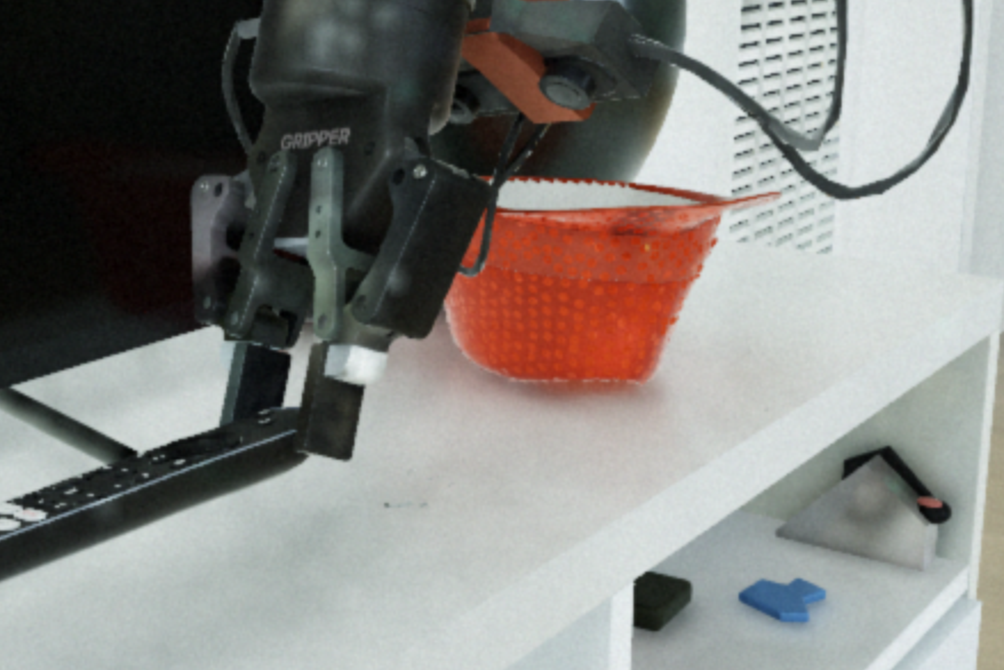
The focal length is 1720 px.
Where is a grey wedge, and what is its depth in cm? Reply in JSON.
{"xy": [854, 508], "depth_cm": 121.5}
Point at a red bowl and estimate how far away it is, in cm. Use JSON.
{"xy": [598, 293], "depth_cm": 86.7}
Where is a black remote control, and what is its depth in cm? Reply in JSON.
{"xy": [113, 488], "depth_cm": 54.1}
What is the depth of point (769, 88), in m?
1.766
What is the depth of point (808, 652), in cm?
106.7
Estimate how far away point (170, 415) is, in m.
0.854
